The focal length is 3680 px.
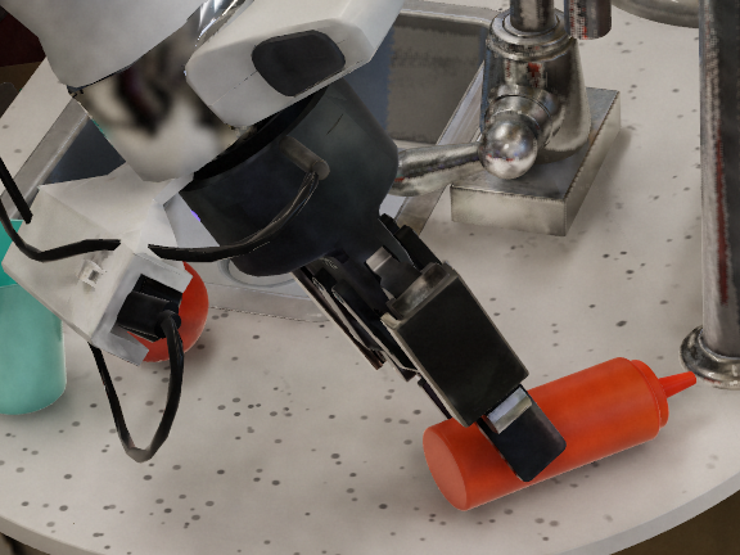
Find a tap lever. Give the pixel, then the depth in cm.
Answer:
(500,139), 151.7 cm

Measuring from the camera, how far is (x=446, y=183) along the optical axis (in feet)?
5.044

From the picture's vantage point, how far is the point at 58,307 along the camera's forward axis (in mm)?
1303

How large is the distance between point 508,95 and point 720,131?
0.161m

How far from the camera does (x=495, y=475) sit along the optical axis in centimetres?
138.5

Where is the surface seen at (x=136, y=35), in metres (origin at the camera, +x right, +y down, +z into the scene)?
(-0.081, -0.085, 1.284)

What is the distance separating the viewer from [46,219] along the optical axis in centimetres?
135.7

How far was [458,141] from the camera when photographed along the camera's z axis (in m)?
1.609

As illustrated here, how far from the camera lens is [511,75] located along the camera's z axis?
1.539 metres

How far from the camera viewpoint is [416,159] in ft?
5.042

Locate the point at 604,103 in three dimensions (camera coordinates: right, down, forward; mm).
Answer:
(102, -76, 1596)

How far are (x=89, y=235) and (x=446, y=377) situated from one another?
0.138m

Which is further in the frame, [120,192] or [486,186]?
[486,186]

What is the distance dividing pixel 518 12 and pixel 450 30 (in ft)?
0.541

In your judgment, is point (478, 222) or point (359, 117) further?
point (478, 222)

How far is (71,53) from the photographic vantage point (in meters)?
1.298

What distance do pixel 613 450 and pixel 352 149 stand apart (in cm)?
17.4
